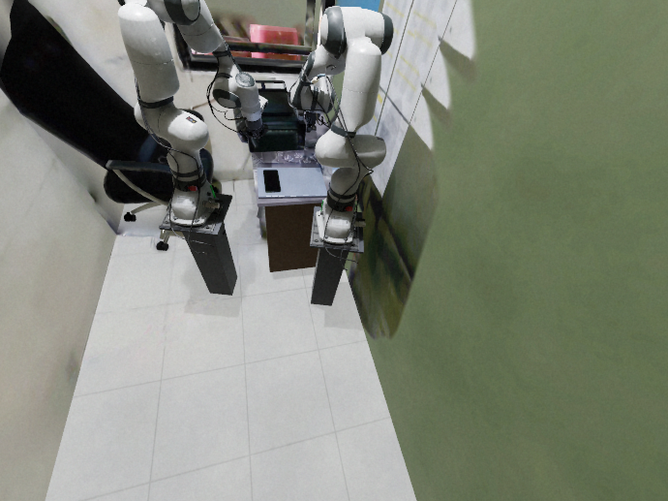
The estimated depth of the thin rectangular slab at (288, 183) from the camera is 133 centimeters.
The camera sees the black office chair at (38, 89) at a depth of 116 centimeters.
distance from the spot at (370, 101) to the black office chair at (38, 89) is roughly 145 centimeters
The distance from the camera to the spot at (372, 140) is 93 centimeters.
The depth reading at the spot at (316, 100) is 113 centimeters.
